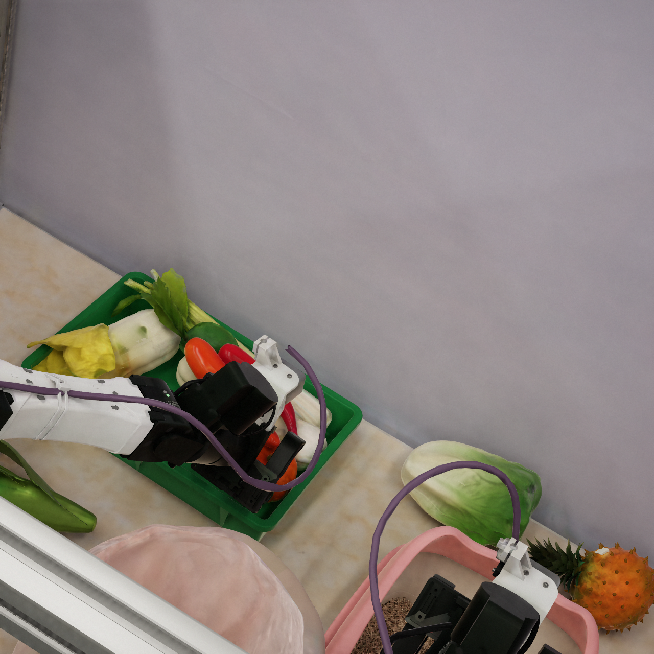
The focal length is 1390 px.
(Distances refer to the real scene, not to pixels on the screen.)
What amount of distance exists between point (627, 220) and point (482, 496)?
400 mm

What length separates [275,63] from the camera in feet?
5.44

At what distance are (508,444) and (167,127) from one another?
0.61 metres

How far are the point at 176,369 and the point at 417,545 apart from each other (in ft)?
1.50

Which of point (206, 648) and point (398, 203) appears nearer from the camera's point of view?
point (206, 648)

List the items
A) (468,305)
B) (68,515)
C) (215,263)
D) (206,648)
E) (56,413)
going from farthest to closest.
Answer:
1. (215,263)
2. (468,305)
3. (68,515)
4. (56,413)
5. (206,648)

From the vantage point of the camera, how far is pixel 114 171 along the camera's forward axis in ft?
6.20

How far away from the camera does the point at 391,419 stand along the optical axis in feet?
6.25

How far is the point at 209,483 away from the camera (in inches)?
68.11

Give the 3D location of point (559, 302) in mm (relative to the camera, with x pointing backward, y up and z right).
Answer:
(-1655, 29, 276)

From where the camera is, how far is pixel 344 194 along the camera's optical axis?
1.72 meters

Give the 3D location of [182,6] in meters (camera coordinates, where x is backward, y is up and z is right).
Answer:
(-1.677, 0.387, -0.174)

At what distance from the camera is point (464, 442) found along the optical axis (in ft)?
6.11

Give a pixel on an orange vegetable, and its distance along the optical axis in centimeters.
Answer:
(205,362), 173.6 centimeters

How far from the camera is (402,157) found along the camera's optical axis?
1.65 meters

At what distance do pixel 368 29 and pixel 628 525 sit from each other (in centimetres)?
72.3

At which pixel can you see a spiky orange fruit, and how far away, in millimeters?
[627,600], 1674 millimeters

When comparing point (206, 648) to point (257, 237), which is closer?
point (206, 648)

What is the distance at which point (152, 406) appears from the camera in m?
1.38
